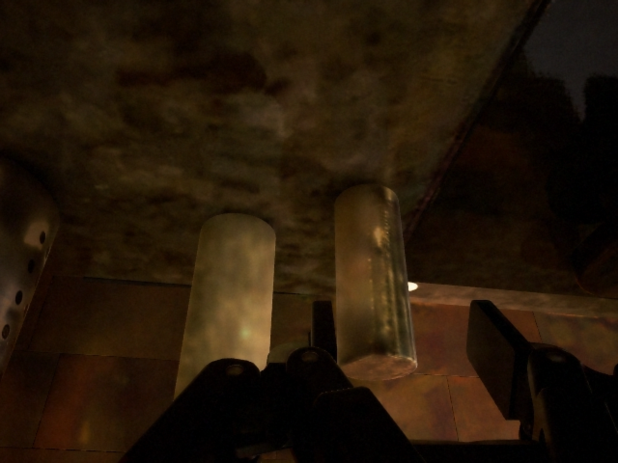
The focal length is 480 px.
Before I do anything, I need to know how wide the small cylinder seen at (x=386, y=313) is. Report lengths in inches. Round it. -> 1 in
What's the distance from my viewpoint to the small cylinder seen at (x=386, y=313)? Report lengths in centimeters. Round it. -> 18 cm
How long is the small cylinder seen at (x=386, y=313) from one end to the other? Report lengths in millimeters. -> 82 mm
